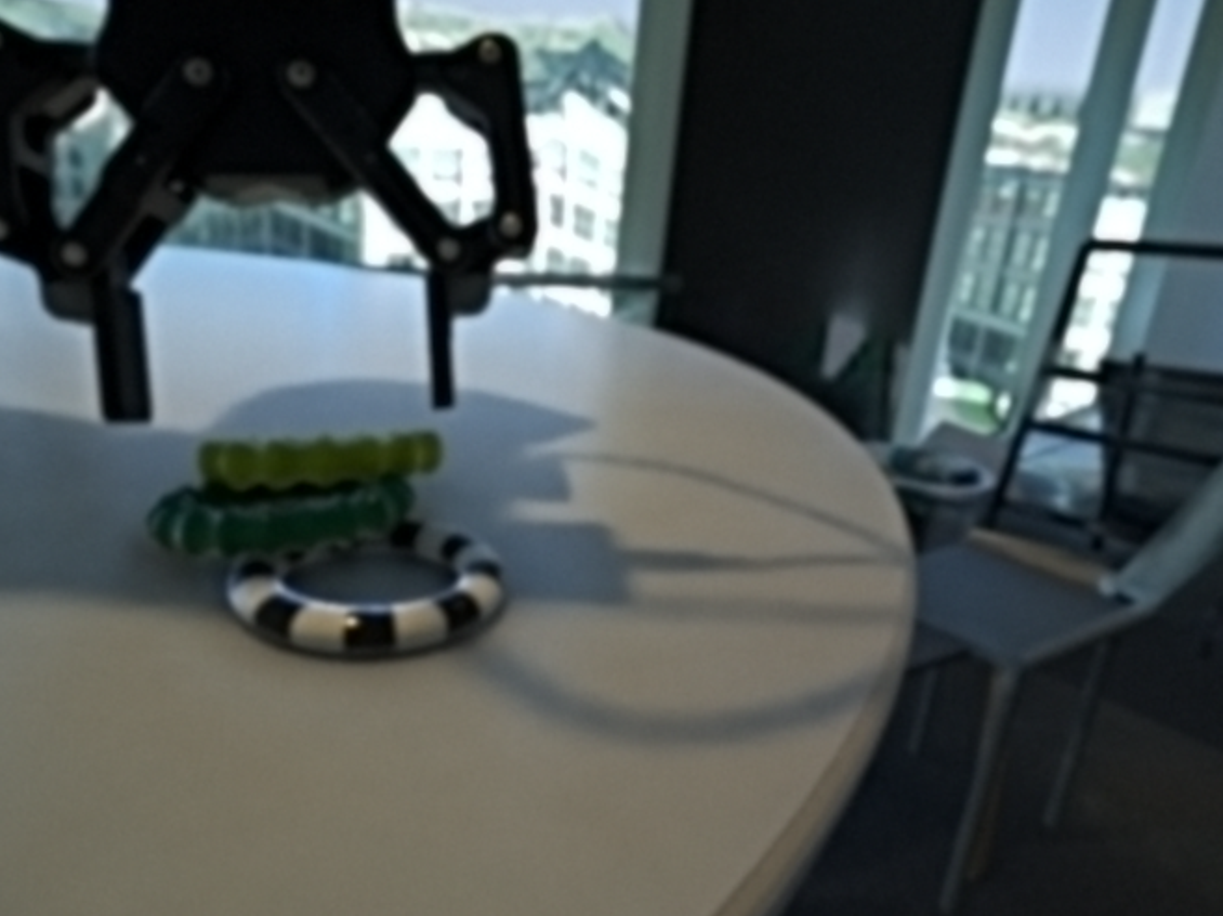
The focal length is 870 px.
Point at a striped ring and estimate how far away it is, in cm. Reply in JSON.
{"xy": [261, 610], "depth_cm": 17.9}
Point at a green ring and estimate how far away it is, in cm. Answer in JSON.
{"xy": [216, 519], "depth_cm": 19.6}
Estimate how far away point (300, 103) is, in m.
0.231
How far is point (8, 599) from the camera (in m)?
0.185
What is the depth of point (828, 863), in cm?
149.4
